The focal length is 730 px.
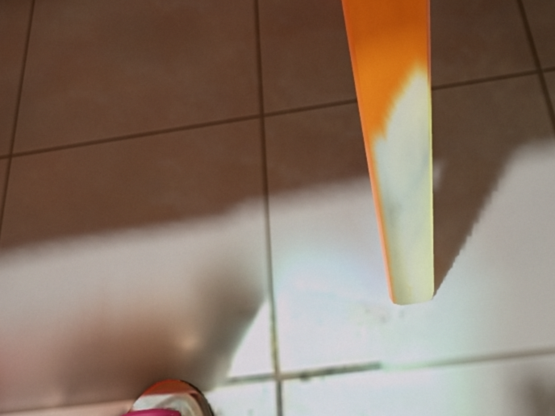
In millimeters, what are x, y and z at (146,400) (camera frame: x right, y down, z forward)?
(-145, 215, 807)

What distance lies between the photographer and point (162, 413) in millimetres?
774

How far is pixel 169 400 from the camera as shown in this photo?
31.56 inches

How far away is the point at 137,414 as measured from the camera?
0.772m

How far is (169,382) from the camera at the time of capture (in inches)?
31.94

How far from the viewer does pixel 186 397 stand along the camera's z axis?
2.621ft

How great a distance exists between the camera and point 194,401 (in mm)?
795

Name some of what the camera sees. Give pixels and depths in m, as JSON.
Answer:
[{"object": "flip flop", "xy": [173, 405], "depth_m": 0.798}]

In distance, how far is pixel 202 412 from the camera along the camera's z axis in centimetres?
78.8

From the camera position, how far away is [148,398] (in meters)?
0.807

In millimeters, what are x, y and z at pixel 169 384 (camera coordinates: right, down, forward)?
(-120, 198, 810)
